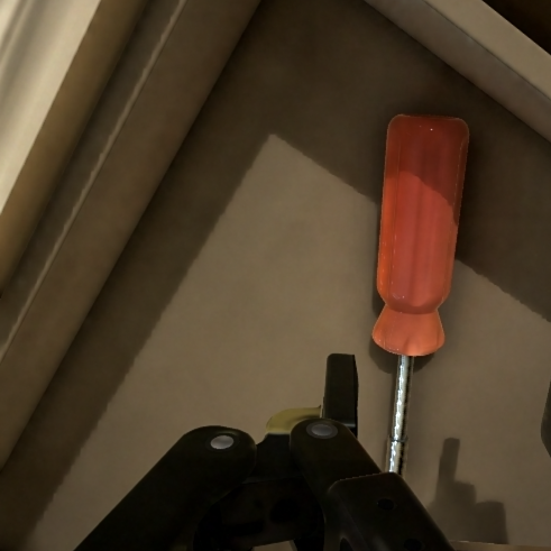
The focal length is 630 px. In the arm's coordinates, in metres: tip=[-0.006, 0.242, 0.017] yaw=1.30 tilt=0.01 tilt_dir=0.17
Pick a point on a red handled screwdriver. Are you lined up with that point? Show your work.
Red handled screwdriver: at (421, 204)
Spot straight below the gripper: (422, 296)
Gap right in the picture ≈ -0.005 m
Gap up in the picture ≈ 0.035 m
Picture right, in the arm's axes = (cos(yaw), sin(yaw)) = (cos(1.30), sin(1.30)) = (0.267, 0.964)
Picture up, in the arm's axes = (-sin(yaw), cos(yaw)) = (-0.964, 0.267)
Move = gap right * picture right + gap up * picture up = -0.005 * (0.267, 0.964) + 0.035 * (-0.964, 0.267) = (-0.035, 0.005) m
Goal = tip + move = (-0.006, 0.242) + (-0.035, 0.005) = (-0.041, 0.247) m
Length of the move = sqrt((-0.035)^2 + 0.005^2) = 0.035 m
Lined up (within 0.02 m)? 0.035 >= 0.02, so no
